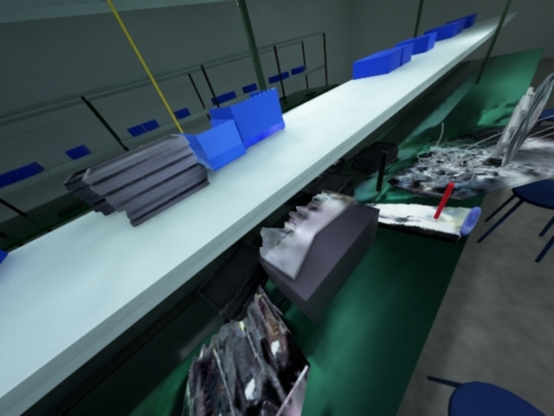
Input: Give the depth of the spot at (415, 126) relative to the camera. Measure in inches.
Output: ~58.7 inches
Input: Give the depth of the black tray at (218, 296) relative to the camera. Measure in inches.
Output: ~24.5 inches
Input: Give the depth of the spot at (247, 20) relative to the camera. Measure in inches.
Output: ~32.5 inches
